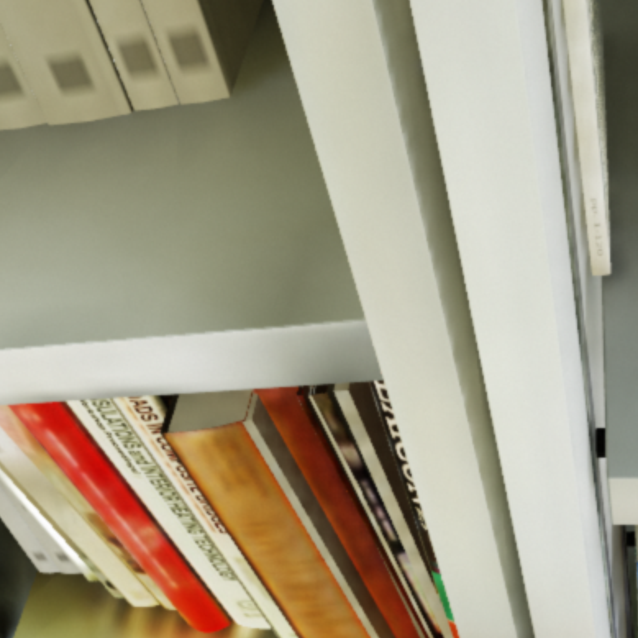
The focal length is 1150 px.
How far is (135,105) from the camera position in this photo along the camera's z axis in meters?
0.43

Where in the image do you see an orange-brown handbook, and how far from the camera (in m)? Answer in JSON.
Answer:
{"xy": [235, 481], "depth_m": 0.561}

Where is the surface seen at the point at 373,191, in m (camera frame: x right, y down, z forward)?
(0.012, -0.027, 0.249)

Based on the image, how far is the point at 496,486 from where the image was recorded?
34.2cm

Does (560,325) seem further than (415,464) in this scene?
No

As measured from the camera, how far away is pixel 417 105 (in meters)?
0.26

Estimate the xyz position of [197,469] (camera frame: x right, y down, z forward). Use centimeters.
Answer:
(-5.9, 7.4, 55.9)

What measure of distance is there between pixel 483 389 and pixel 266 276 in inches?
2.87

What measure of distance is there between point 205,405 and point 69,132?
0.16m

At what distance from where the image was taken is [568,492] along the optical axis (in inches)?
12.17

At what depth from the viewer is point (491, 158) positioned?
9.29 inches

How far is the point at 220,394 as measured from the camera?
550 mm

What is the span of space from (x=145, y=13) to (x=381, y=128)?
19.7cm

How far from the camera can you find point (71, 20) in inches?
16.17

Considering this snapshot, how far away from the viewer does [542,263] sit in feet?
0.83

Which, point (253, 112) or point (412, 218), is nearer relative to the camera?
point (412, 218)

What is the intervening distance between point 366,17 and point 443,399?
109mm
